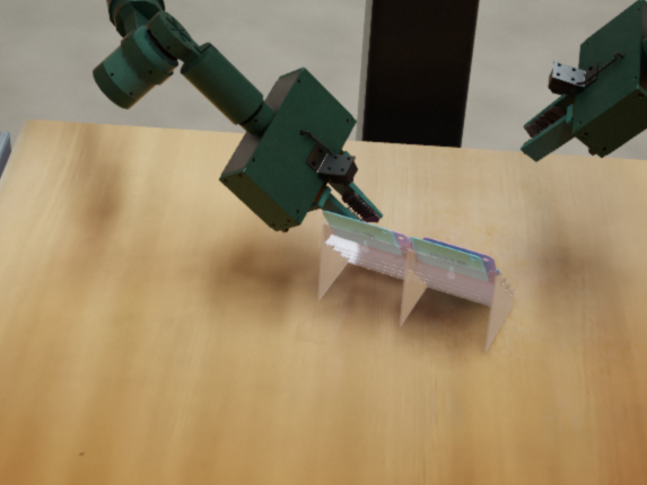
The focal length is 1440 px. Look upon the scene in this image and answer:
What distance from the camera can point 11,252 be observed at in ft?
5.437

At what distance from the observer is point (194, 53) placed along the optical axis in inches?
57.01

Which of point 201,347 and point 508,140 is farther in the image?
point 508,140

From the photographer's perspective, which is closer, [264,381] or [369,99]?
[264,381]

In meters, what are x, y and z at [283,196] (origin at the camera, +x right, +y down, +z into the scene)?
(-0.041, -0.047, 1.483)

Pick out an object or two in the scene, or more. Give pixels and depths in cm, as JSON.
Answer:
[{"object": "sunflower flash card", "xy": [422, 249], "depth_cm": 150.3}, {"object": "clear card holder", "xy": [369, 256], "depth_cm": 155.2}]

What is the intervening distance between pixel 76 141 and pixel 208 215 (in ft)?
0.775

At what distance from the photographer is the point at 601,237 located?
1740 mm

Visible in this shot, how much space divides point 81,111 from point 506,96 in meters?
1.017

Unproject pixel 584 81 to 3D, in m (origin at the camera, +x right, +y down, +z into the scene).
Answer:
(0.264, -0.163, 1.454)

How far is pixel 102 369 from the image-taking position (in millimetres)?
1500

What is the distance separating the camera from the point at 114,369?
150.1 cm

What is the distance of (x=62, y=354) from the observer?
1.516m

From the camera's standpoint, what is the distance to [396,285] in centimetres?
164.1

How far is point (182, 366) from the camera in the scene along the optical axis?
1.510 m

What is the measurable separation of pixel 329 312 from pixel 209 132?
40.1cm

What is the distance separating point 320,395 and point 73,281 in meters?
0.328
